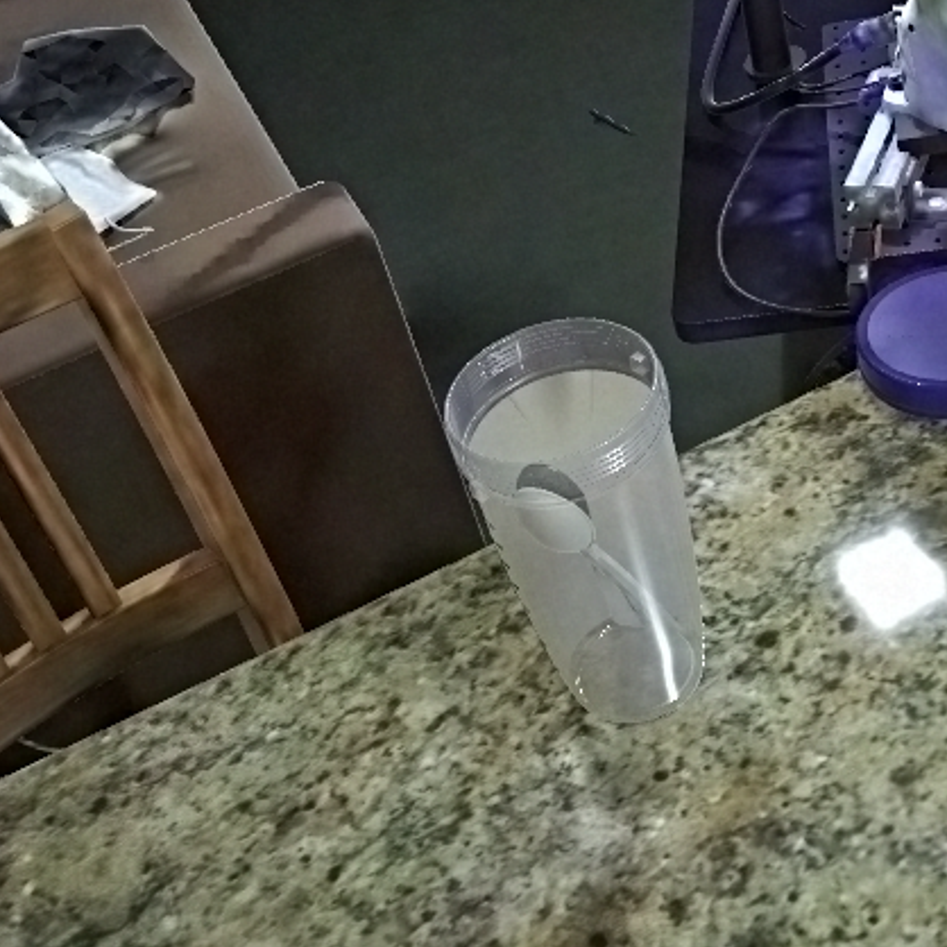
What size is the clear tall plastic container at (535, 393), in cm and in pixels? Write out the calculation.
True span ≈ 19.7 cm
Opposite edges: (542, 323), (607, 720)
Span in the image = √((607 - 542)² + (720 - 323)²) = 402 px
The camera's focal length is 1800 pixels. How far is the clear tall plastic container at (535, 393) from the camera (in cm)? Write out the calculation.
Depth = focal length × true span / span in the image = 1800 × 19.7 / 402 = 88.2 cm
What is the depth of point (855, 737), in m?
0.842
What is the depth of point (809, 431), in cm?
101.9
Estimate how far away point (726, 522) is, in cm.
97.4
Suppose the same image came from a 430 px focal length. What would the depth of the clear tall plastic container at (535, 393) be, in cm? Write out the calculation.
Depth = focal length × true span / span in the image = 430 × 19.7 / 402 = 21.1 cm
